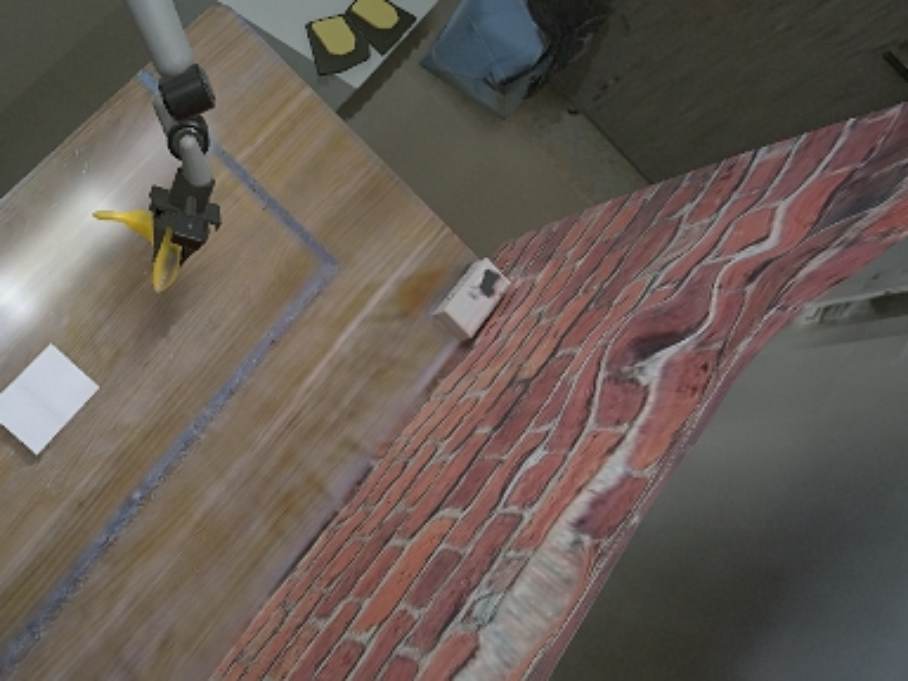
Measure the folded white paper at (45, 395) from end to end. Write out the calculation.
True size ≈ 14.5 cm
Opposite edges: (9, 432), (75, 366)
Size in the image = sqrt((75 - 9)^2 + (432 - 366)^2) = 93 px
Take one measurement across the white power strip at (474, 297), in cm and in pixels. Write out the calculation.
True size ≈ 14.7 cm
Opposite edges: (448, 331), (497, 269)
Size in the image = sqrt((497 - 448)^2 + (331 - 269)^2) = 79 px
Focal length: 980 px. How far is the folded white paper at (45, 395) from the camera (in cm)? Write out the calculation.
Distance from the camera = focal length * true size / size in the image = 980 * 14.5 / 93 = 152.8 cm
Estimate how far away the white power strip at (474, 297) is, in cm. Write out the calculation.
Distance from the camera = focal length * true size / size in the image = 980 * 14.7 / 79 = 182.4 cm
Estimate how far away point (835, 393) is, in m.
2.089
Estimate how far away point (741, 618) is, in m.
1.840
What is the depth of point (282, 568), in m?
1.601
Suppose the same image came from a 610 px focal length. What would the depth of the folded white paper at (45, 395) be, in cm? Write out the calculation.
Distance from the camera = focal length * true size / size in the image = 610 * 14.5 / 93 = 95.1 cm
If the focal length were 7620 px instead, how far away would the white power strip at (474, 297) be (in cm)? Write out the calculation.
Distance from the camera = focal length * true size / size in the image = 7620 * 14.7 / 79 = 1417.9 cm
